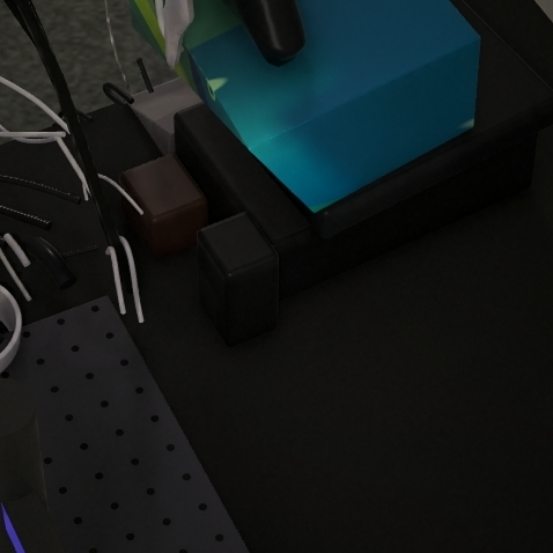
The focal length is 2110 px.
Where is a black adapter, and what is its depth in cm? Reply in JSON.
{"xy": [243, 306], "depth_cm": 141.7}
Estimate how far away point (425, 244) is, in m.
1.510
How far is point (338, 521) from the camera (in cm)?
136.6
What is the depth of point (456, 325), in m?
1.465
